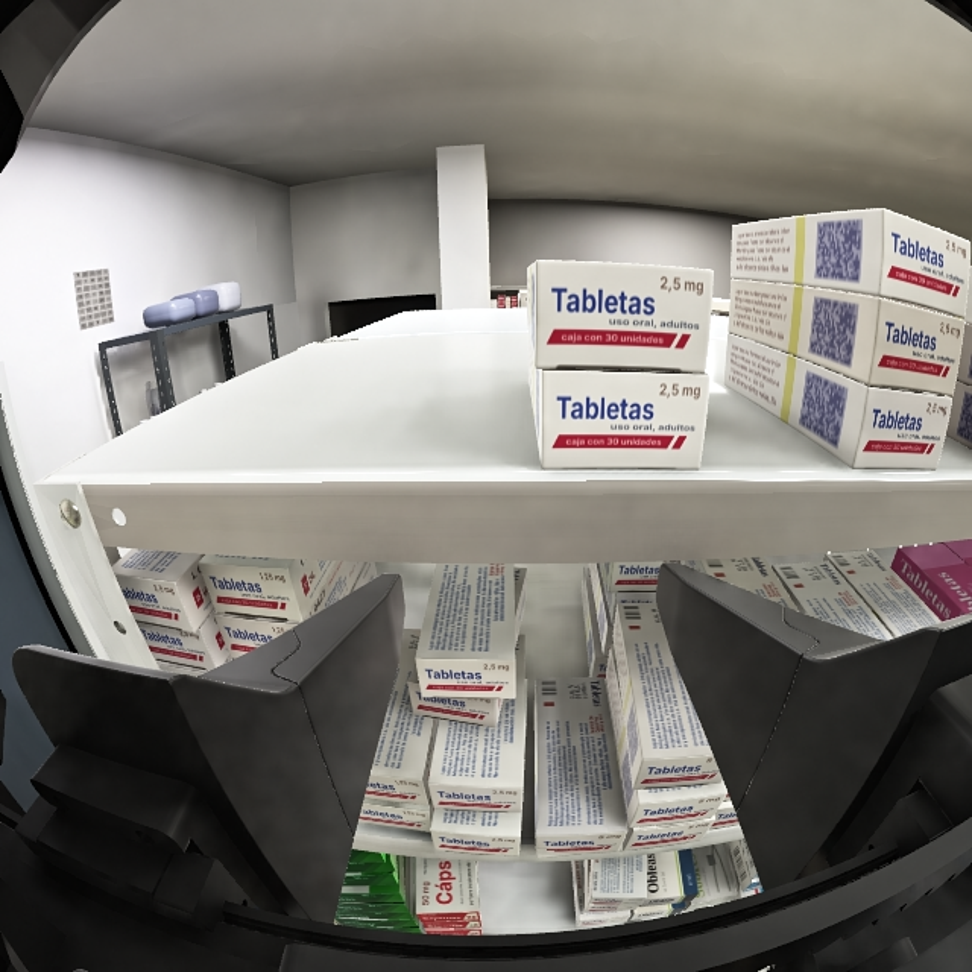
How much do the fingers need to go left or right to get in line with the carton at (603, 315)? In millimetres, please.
Right: 17 mm
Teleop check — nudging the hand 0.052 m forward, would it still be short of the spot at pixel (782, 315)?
Yes
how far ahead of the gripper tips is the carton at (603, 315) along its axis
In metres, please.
Approximately 0.017 m
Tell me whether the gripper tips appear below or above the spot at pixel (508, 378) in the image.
Below
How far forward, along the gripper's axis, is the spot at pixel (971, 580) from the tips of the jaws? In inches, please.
Approximately 3.7 in
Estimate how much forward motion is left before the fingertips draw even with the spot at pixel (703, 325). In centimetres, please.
Approximately 1.6 cm
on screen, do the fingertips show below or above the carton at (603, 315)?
Below
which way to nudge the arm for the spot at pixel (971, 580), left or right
Right
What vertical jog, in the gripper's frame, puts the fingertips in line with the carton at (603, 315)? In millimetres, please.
Up: 61 mm
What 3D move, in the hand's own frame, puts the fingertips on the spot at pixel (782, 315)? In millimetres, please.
Right: 101 mm, up: 70 mm and forward: 71 mm
